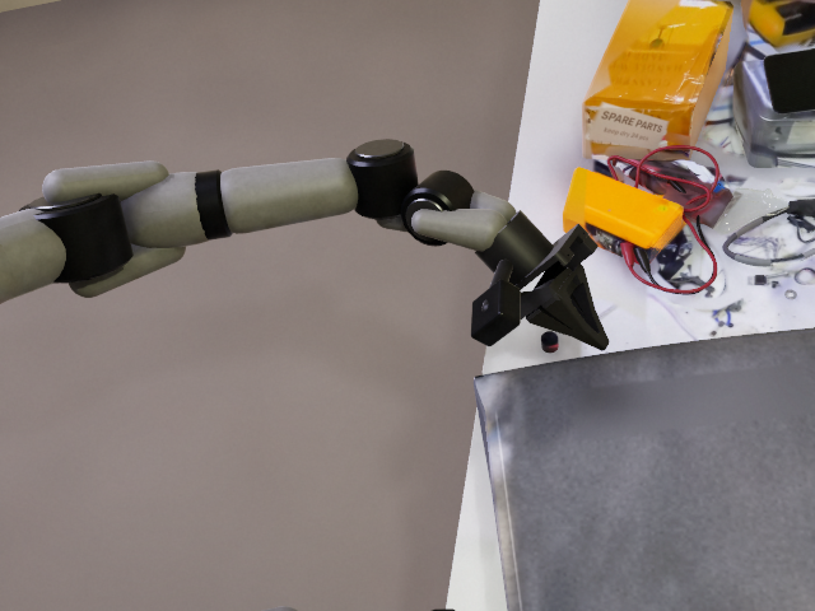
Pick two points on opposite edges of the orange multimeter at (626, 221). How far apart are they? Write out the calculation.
True span: about 12.0 cm
Endpoints: (566, 199), (671, 238)
Span in pixels = sqrt((671 - 566)^2 + (238 - 199)^2) = 112 px
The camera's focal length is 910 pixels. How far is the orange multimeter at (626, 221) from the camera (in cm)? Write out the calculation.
Distance = focal length * true span / span in pixels = 910 * 12.0 / 112 = 97.5 cm
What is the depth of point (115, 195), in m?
0.813
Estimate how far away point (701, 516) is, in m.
0.727
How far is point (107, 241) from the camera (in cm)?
79.7
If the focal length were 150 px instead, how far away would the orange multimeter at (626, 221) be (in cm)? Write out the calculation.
Distance = focal length * true span / span in pixels = 150 * 12.0 / 112 = 16.1 cm
